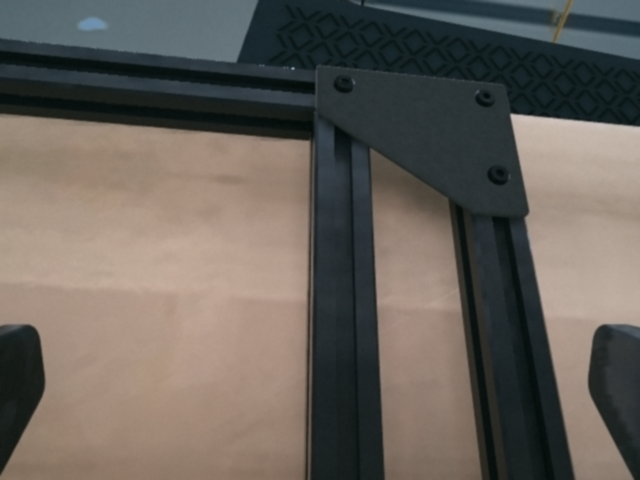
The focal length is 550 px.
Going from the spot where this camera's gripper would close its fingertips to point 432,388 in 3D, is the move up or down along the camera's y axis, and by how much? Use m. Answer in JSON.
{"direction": "down", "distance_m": 0.029}

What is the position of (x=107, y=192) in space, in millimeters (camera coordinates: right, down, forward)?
(-76, -17, 194)

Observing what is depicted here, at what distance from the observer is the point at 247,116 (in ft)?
0.686

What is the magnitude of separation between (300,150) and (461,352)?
0.316 ft

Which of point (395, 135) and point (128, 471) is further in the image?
point (395, 135)

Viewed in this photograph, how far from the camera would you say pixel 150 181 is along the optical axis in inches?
7.83

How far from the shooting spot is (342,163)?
0.639ft

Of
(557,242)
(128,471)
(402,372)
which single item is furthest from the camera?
(557,242)

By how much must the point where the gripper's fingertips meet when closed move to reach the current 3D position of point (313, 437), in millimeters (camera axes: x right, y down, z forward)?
(-1, 34, 66)

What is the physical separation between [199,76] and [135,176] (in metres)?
0.044

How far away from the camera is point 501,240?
0.189 meters

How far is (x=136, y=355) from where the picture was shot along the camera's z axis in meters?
0.170

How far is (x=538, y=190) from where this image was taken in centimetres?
22.1

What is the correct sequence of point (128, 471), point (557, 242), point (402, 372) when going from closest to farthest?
1. point (128, 471)
2. point (402, 372)
3. point (557, 242)

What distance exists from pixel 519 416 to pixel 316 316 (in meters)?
0.065

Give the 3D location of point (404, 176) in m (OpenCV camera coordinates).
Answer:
(0.033, -0.025, 0.215)

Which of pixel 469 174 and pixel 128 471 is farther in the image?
pixel 469 174

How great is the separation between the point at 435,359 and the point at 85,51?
16.4 cm

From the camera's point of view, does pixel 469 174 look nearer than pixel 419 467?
No

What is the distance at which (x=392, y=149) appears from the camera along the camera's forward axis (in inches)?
7.52

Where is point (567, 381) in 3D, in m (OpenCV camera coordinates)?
(0.084, 0.048, 0.185)

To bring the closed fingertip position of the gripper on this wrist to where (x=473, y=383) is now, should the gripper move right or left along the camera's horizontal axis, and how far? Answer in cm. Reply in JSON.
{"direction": "right", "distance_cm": 5.0}

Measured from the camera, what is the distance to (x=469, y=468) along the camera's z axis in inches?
6.61

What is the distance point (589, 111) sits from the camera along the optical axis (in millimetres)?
797

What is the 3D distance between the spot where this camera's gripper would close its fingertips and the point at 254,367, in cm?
9.7

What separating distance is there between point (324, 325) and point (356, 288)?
1.6 centimetres

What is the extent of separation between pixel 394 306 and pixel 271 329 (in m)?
0.043
